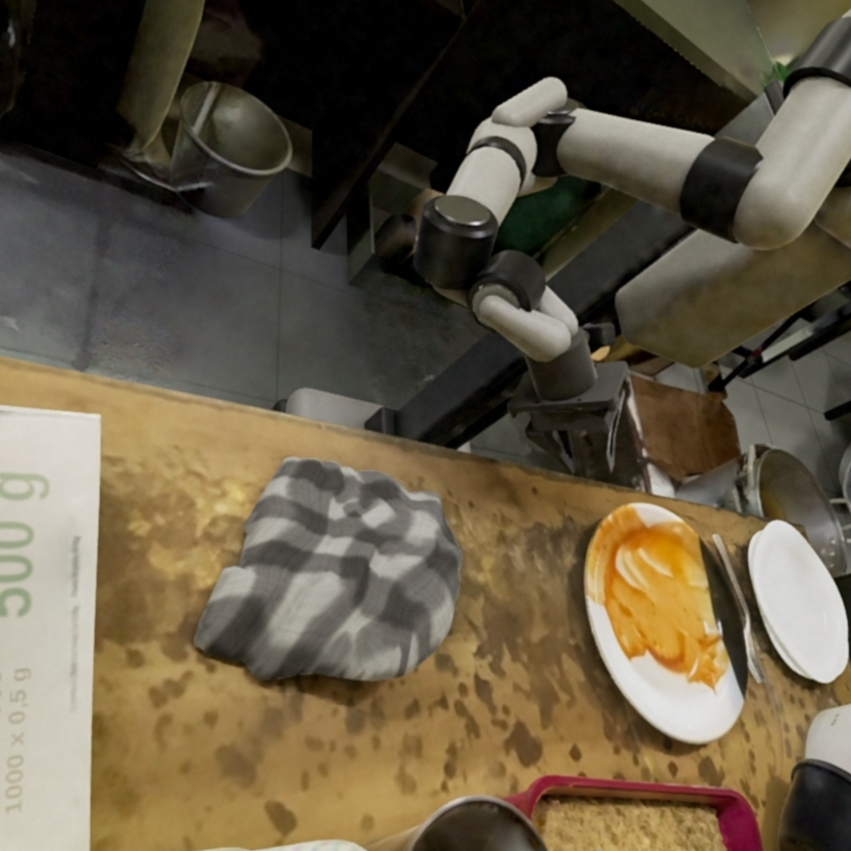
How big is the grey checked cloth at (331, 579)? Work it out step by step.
Physical size ~ 17.0 cm
Edges: (244, 547), (450, 624)
Size in pixels = sqrt((450 - 244)**2 + (624 - 547)**2) = 220 px
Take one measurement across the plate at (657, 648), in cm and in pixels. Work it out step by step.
Physical size ~ 26.5 cm
Edges: (619, 506), (713, 740)
Size in pixels = sqrt((713 - 619)**2 + (740 - 506)**2) = 252 px
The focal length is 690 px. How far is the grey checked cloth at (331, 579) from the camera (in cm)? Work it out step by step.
Depth = focal length * physical size / size in pixels = 690 * 17.0 / 220 = 53.3 cm
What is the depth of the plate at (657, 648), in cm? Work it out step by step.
Depth = focal length * physical size / size in pixels = 690 * 26.5 / 252 = 72.6 cm
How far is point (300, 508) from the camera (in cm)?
53.8
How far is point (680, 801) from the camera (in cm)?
63.2
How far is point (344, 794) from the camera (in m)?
0.50
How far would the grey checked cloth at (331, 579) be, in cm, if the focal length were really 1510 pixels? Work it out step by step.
Depth = focal length * physical size / size in pixels = 1510 * 17.0 / 220 = 116.7 cm
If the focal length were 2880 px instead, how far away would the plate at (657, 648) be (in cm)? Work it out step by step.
Depth = focal length * physical size / size in pixels = 2880 * 26.5 / 252 = 302.9 cm
